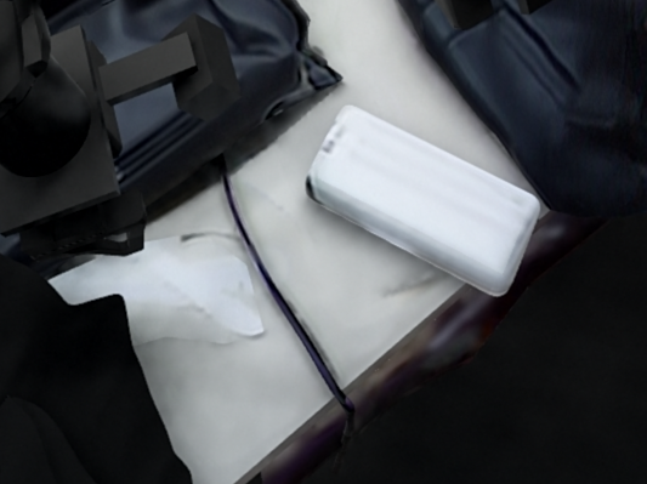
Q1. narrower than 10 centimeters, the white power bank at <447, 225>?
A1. yes

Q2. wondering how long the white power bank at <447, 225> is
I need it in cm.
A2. 15.0

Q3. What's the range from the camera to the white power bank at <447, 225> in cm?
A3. 56.7

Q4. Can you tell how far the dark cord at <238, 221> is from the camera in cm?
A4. 59.3

